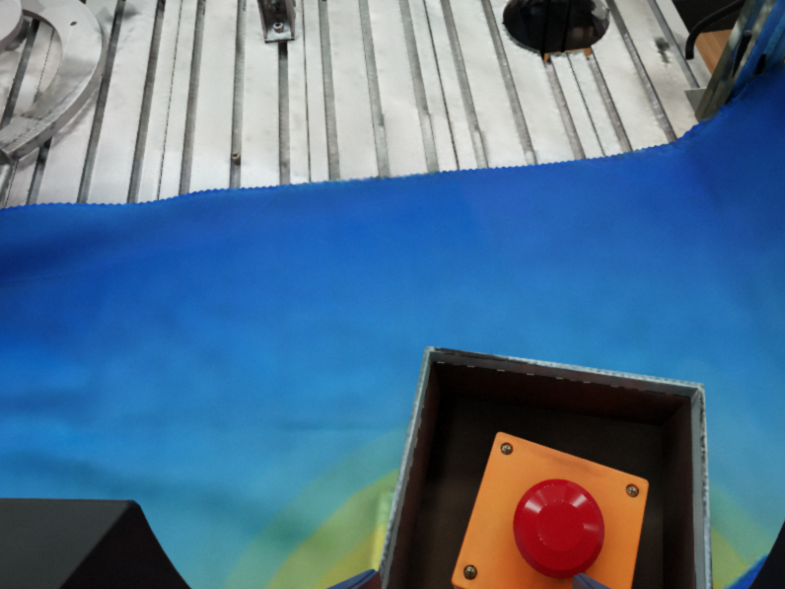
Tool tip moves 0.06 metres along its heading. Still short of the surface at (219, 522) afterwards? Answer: yes
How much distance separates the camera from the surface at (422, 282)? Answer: 0.418 metres
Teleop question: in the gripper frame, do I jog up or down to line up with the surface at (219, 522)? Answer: down
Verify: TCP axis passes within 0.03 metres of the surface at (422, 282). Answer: no
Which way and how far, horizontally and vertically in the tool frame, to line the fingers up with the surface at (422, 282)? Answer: left by 0.044 metres; down by 0.034 metres
